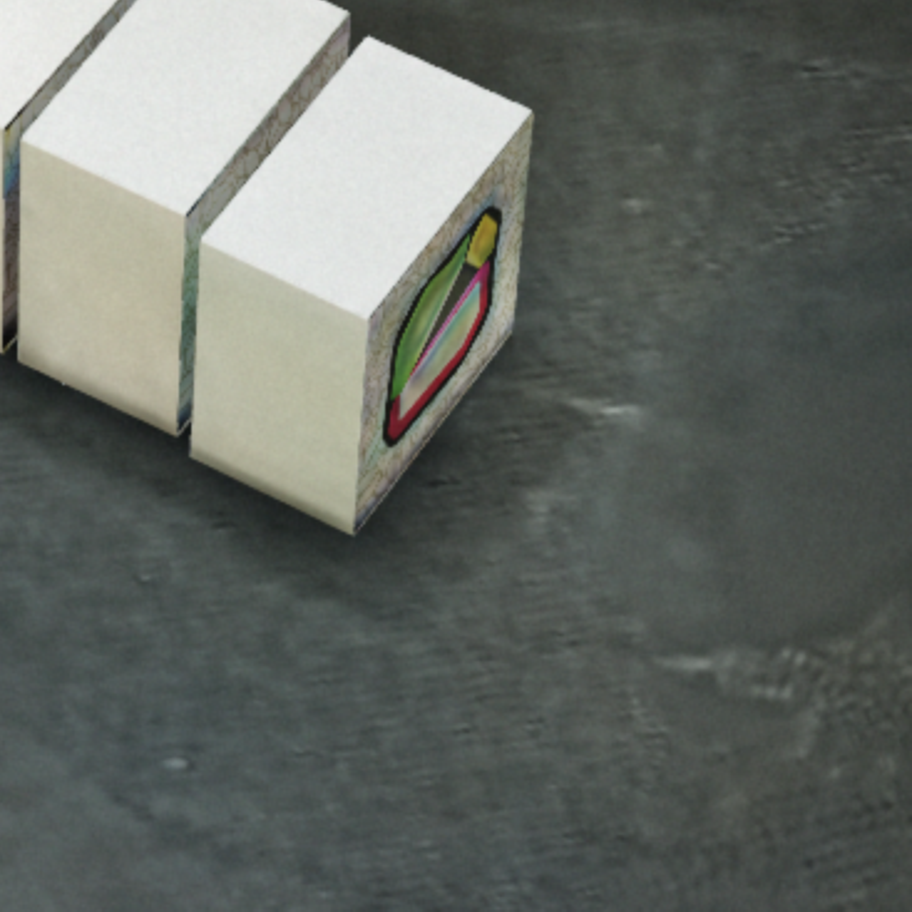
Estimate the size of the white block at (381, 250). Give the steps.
Real size ≈ 5.2 cm
Endpoints: (213, 469), (500, 96)
Size in the image = √((500 - 213)² + (469 - 96)²) = 471 px
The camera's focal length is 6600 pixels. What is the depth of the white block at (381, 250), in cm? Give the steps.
Distance from the camera = focal length · real size / size in the image = 6600 · 5.2 / 471 = 72.9 cm
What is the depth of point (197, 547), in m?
0.71
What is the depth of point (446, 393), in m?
0.72
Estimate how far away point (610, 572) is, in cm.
71.1
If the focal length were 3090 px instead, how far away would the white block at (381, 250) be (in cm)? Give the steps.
Distance from the camera = focal length · real size / size in the image = 3090 · 5.2 / 471 = 34.1 cm
